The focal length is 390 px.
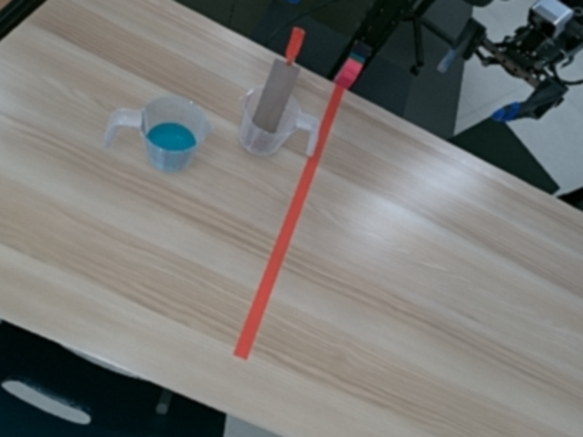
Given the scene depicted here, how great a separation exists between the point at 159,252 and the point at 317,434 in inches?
12.42

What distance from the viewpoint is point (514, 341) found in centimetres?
69.3

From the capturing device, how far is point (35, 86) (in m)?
0.56

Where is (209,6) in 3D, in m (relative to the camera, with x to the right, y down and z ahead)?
(-0.318, -0.821, 1.399)

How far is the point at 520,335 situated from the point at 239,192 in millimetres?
533

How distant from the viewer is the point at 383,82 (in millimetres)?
1148

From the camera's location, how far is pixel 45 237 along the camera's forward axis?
0.50 meters

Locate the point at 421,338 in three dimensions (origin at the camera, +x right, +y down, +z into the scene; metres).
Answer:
(0.200, 0.182, 0.635)

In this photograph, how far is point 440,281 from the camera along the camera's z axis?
68.5 centimetres

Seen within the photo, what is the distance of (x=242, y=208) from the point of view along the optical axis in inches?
23.87

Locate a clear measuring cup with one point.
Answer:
(181, 138)

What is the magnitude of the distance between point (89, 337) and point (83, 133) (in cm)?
29.0

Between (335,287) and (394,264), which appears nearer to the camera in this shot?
(335,287)

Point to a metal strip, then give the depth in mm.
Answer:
(275, 90), 597 mm

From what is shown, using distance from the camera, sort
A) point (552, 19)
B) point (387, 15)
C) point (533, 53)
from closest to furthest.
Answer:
point (552, 19) < point (533, 53) < point (387, 15)

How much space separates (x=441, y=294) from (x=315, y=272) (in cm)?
22.6

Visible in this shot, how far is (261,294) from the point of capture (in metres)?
0.57

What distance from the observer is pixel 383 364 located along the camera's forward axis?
0.60 m
